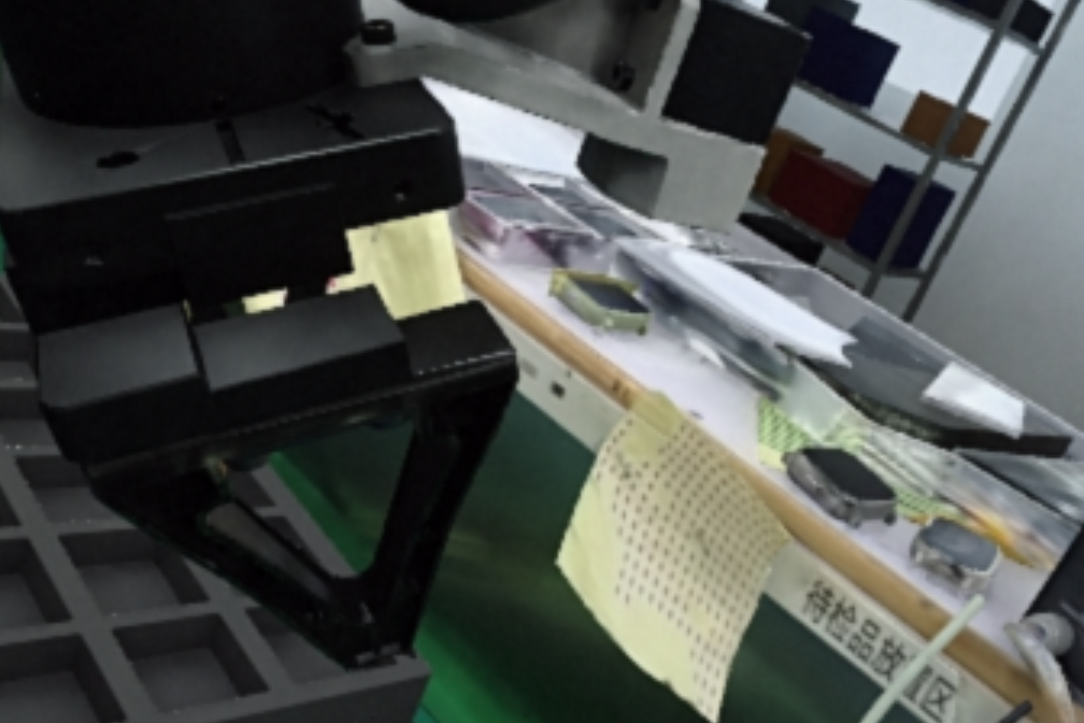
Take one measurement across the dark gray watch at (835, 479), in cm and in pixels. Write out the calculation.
Physical span ≈ 4.8 cm
Edge pixels: (800, 448), (879, 519)
Apparent span = √((879 - 800)² + (519 - 448)²) = 106 px
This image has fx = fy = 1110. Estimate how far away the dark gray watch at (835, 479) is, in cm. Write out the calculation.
Distance = focal length · physical span / apparent span = 1110 · 4.8 / 106 = 50.3 cm
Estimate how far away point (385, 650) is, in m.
0.217
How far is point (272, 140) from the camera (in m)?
0.164
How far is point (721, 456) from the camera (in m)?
0.511
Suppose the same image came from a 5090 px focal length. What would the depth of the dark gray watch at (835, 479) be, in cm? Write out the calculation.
Distance = focal length · physical span / apparent span = 5090 · 4.8 / 106 = 230.5 cm
